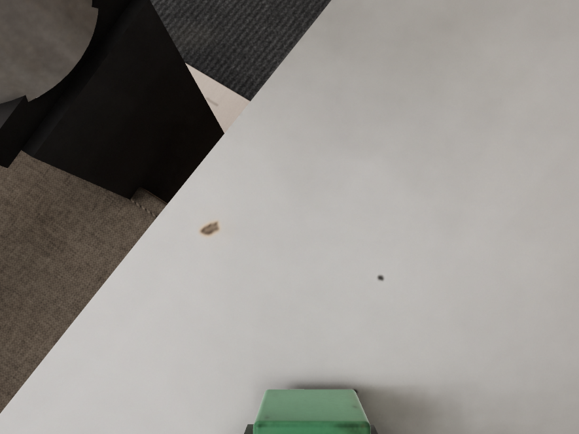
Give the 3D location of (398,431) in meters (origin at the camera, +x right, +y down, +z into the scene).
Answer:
(0.060, 0.117, 0.205)

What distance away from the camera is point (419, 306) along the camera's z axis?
0.705 feet

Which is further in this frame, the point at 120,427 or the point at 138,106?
the point at 138,106

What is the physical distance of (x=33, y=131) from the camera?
272mm

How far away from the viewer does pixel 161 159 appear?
0.430 m

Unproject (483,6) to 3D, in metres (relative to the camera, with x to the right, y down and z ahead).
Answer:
(0.123, -0.133, 0.241)

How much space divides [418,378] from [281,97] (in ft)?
0.597

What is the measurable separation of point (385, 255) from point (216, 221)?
100 millimetres

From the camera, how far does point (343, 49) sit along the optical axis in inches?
9.45

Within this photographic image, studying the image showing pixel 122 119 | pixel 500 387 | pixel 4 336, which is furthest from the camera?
pixel 4 336

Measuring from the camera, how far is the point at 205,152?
52.7cm

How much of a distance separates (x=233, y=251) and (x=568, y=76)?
230mm

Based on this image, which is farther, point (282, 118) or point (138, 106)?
point (138, 106)

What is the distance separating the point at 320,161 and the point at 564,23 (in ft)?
0.583

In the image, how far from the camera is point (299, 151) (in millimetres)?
231

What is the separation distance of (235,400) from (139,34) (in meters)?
0.267

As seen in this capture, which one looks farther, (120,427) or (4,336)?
(4,336)

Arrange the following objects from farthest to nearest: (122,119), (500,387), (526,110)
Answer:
(122,119)
(526,110)
(500,387)

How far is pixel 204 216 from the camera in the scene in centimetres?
22.7

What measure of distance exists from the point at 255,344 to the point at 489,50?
228mm

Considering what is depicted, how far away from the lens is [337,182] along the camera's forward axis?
22.7 cm

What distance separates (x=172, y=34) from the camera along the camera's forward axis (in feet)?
3.139

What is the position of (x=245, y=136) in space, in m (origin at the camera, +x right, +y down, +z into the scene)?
(-0.026, -0.049, 0.234)
